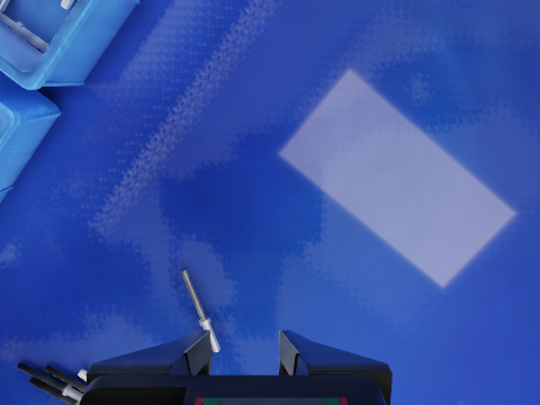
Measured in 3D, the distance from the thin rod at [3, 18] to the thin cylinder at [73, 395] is 19.3 centimeters.
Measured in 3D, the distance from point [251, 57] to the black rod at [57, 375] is 19.5 centimeters.
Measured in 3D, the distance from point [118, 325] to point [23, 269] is 5.7 centimeters.
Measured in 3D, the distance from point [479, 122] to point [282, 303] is 13.1 centimeters.
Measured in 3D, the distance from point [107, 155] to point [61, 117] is 2.8 centimeters.
